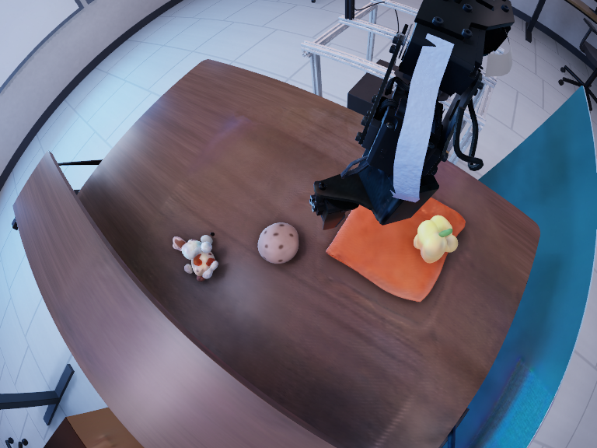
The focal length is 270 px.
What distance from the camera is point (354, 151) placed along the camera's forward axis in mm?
406

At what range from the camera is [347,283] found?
1.106ft

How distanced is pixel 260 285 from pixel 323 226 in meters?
0.16

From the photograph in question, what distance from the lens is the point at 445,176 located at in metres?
0.38

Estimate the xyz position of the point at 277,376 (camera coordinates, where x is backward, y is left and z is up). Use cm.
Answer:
(-30.3, 2.6, -19.4)

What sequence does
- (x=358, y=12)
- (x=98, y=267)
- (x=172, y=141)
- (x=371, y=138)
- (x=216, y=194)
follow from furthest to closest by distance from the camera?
(x=358, y=12) > (x=172, y=141) > (x=216, y=194) > (x=98, y=267) > (x=371, y=138)

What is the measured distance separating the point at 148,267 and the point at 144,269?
0.01 m

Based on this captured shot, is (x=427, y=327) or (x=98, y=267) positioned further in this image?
(x=427, y=327)

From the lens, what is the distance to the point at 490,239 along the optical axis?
332mm

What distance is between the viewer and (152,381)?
19.5 cm

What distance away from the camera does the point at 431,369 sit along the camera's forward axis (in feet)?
0.93

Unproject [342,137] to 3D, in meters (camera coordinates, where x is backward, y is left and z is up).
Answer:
(-0.417, -0.071, 0.141)

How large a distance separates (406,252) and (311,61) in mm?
555

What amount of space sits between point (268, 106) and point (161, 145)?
22.0 centimetres

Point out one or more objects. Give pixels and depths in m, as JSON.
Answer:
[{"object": "yellow bell pepper toy", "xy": [440, 231], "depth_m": 0.280}]

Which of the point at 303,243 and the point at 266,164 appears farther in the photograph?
the point at 266,164

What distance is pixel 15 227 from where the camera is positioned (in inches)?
12.58

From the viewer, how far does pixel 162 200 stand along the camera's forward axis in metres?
0.41
